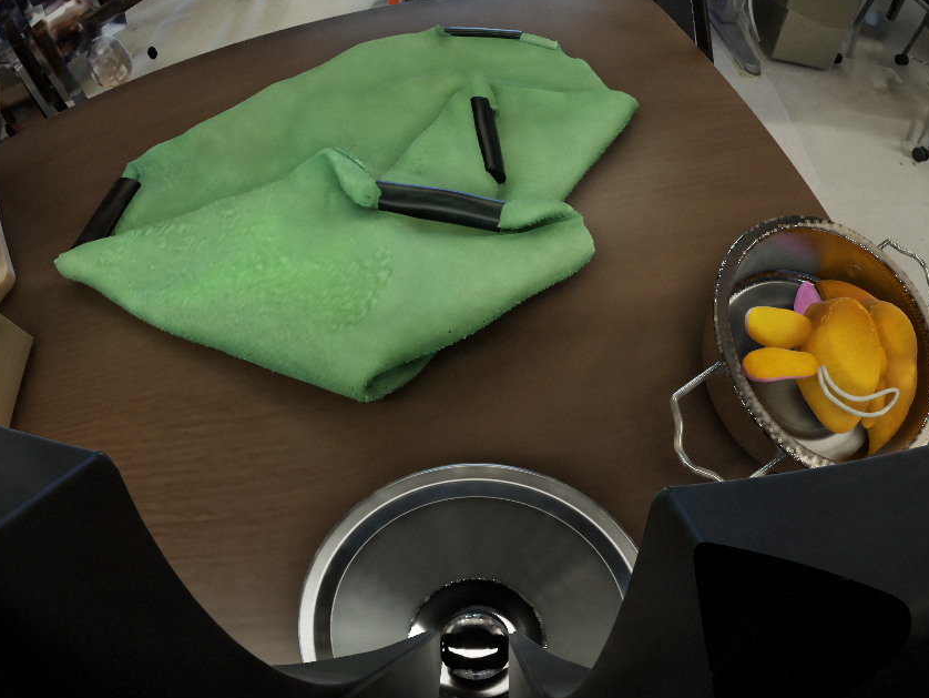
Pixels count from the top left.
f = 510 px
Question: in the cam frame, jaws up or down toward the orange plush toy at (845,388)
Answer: Up.

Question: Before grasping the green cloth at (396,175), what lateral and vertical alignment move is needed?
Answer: Left by 1.4 inches, then up by 4.4 inches.

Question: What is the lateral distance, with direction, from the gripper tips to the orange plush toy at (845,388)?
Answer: Right by 4.6 inches.

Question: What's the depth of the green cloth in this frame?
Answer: ~7.7 inches.

